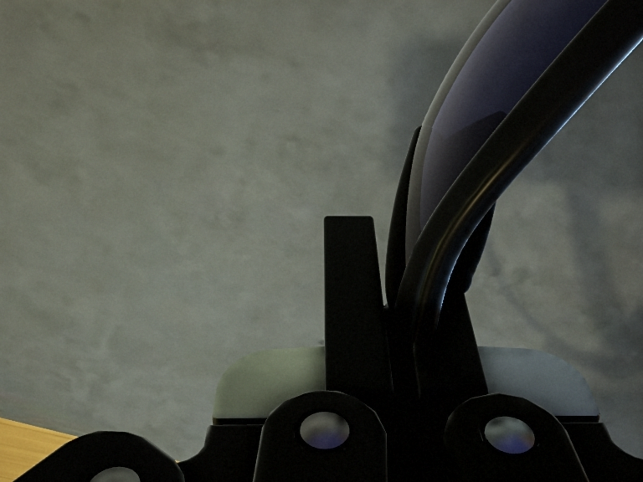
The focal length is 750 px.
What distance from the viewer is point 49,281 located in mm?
174

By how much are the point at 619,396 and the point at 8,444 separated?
1.29 m

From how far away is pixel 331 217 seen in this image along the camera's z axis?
0.11m

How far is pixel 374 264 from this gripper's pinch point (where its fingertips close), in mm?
17

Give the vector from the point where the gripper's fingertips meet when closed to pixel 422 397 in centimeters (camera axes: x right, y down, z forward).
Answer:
(0.1, 1.1, -3.6)

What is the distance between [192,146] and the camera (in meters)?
0.16

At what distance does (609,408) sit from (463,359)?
0.435 feet

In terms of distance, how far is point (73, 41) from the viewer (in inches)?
5.66

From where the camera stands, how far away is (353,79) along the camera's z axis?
148 mm

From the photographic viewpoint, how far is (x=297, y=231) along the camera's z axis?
167mm

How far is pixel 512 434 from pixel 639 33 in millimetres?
39

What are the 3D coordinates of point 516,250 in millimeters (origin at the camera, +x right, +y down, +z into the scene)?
(44, 2, 170)

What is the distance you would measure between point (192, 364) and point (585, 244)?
98mm

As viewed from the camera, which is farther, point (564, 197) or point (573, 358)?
point (573, 358)

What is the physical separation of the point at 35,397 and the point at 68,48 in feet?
0.31

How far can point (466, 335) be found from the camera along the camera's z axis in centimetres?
8.5

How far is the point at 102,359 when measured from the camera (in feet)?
0.61

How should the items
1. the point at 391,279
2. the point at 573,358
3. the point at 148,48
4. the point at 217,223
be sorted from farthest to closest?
1. the point at 573,358
2. the point at 217,223
3. the point at 148,48
4. the point at 391,279

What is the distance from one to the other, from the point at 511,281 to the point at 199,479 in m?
0.12

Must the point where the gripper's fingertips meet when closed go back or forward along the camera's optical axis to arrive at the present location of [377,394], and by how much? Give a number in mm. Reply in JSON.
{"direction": "back", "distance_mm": 36}

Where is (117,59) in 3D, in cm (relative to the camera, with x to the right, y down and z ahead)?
(-3.9, -3.5, 14.6)

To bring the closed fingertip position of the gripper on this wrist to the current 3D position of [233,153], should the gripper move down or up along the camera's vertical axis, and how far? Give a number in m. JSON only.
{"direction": "up", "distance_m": 0.023}

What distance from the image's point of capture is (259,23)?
0.466ft

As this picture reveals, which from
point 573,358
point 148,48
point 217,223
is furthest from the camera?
point 573,358

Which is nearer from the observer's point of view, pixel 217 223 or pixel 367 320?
pixel 367 320

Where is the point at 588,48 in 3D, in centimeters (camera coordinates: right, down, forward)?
(2.5, -1.8, 7.1)

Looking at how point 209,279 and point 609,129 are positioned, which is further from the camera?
point 209,279
